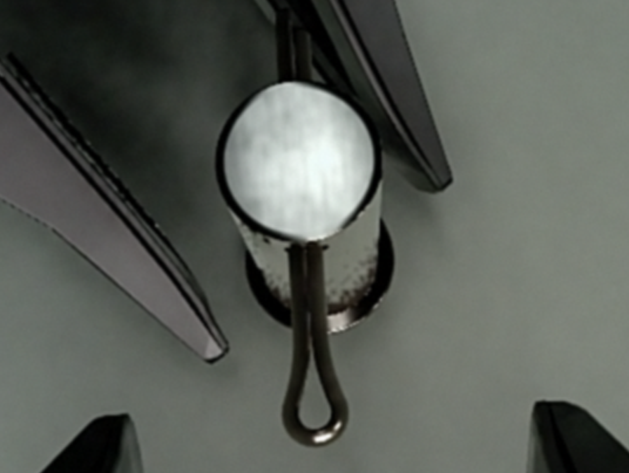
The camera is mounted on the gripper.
[request] Say the depth of the silver metal pin at pixel (319,178). Measure in mm.
[reply] Approximately 133 mm.
[request] Tell me if the cotter pin at pixel (312,267) is nearer to the camera than 100 mm. True or false?
[reply] False.
[request] Give me the depth of the surface at (121,360). Measure in mm.
[reply] Approximately 195 mm.
[request] What's the z-distance of the surface at (166,435) from the camera? Measure in mm.
[reply] Approximately 192 mm.
[request] How far back from the lens is the surface at (124,72)? Measure in mm.
[reply] Approximately 206 mm.
[request] Say which is nearer to the lens: the surface at (352,182) or the surface at (385,100).
[reply] The surface at (352,182).
[request] how far away is the surface at (237,16) from the camera in this shot
Measure in mm.
[reply] Approximately 207 mm.
[request] The surface at (410,171) — depth? Measure in mm.
[reply] Approximately 181 mm.
